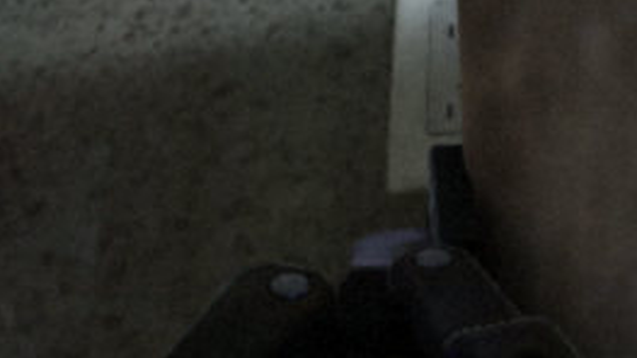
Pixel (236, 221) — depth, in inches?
approximately 17.2 in
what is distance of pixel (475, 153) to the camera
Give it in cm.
approximately 14.7 cm
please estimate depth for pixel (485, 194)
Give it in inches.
approximately 5.6 in
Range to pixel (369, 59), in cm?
approximately 43.6 cm
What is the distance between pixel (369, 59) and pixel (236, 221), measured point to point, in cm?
approximately 9.7 cm
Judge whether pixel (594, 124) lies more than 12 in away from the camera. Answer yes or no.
no
